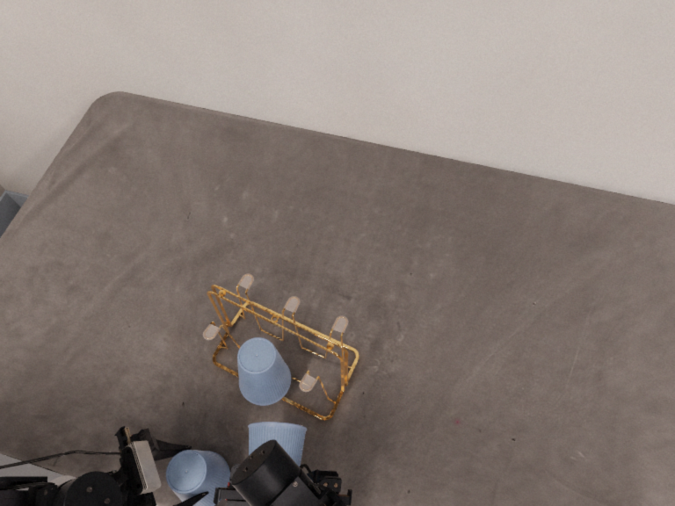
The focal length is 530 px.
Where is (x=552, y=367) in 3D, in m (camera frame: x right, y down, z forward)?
(0.362, 0.193, 0.897)

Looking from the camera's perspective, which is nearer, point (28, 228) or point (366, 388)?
point (366, 388)

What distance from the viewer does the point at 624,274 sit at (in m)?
0.975

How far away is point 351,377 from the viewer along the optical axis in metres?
0.899

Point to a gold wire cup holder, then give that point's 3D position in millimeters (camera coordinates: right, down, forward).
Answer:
(247,280), at (-140, 43, 830)

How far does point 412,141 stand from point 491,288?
0.360 metres

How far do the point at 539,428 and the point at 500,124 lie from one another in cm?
55.3

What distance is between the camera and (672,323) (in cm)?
92.8

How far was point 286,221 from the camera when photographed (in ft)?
3.447

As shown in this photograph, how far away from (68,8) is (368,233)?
744 mm

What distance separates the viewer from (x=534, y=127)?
3.294 ft

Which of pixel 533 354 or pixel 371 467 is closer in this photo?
pixel 371 467

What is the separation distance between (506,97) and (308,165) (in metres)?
0.410

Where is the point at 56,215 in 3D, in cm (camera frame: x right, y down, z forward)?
(-56.6, -7.5, 107.3)

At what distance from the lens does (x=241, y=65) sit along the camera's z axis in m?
1.066

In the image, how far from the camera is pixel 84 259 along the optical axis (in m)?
1.022

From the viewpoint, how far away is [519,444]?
0.841 m
